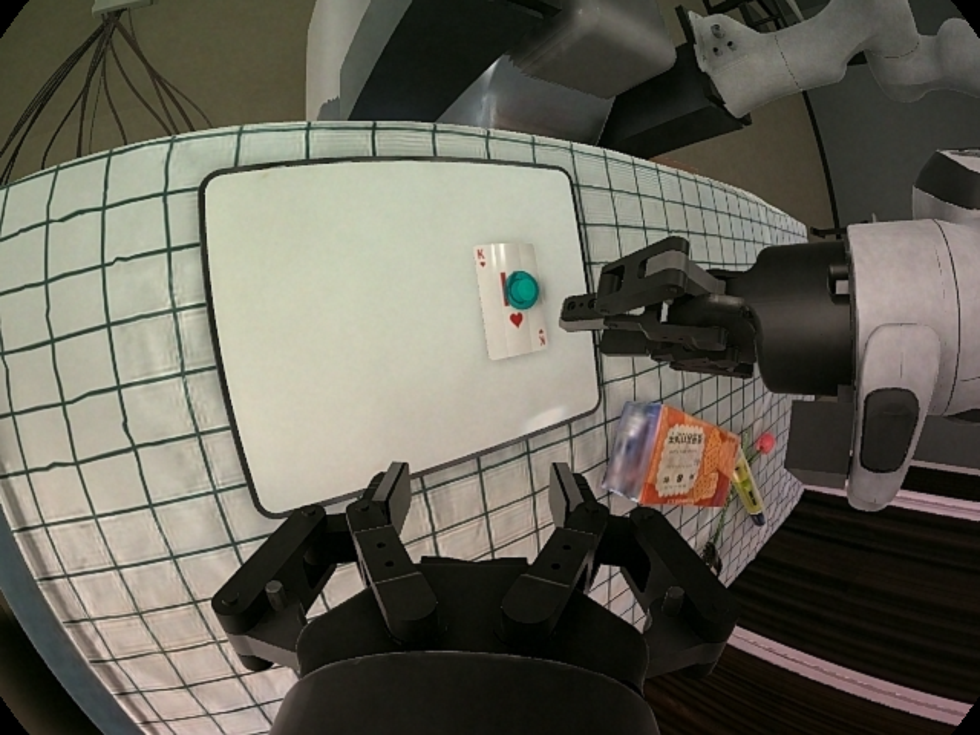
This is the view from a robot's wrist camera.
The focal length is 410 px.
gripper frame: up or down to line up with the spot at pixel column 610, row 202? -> In the gripper frame, the vertical direction toward the spot at pixel column 610, row 202 is up.
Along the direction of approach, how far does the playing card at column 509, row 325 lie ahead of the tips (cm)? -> That'd be 14.4 cm.
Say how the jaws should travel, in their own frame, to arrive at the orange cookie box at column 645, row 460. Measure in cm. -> It's 14.9 cm right, 7.2 cm down and 16.6 cm forward.
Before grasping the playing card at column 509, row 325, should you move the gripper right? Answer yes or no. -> yes
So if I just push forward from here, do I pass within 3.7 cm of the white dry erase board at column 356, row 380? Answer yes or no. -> no
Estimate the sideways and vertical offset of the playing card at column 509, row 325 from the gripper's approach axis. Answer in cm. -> To line the gripper up with the playing card at column 509, row 325 in its own frame, it should move 1.9 cm right and 5.3 cm up.
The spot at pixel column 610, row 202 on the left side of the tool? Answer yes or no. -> no
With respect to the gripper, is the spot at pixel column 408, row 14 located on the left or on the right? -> From what I can see, left.
